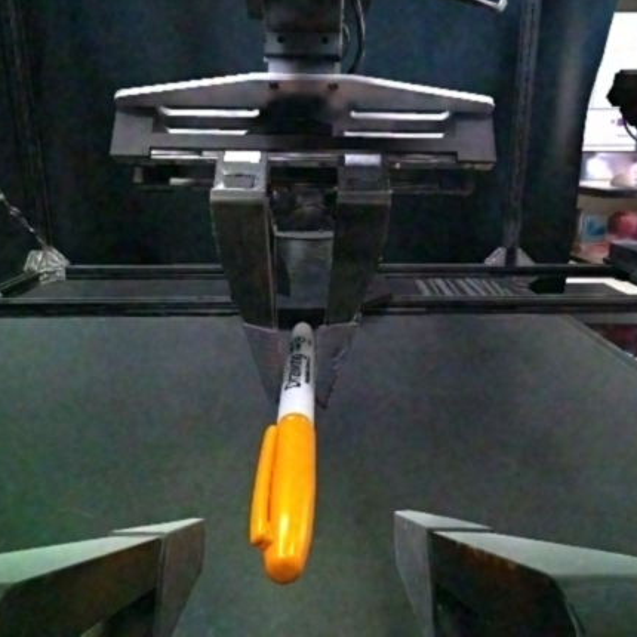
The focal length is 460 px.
* **point (x=40, y=442) left/right from fingers (centimetres; use signs: + is right):** -19.4
* **the marker pen near (x=299, y=399) forward separation from the gripper tips along the approach axis (centimetres):** 4.0
* **point (x=245, y=270) from gripper fingertips (centimetres):** 8.6
* **L/R offset from the gripper to the marker pen near (x=299, y=399) (centimetres; use signs: + is right):** -0.2
* **point (x=348, y=365) separation from fingertips (centimetres):** 33.7
* **point (x=40, y=442) range from camera (centimetres):** 33.0
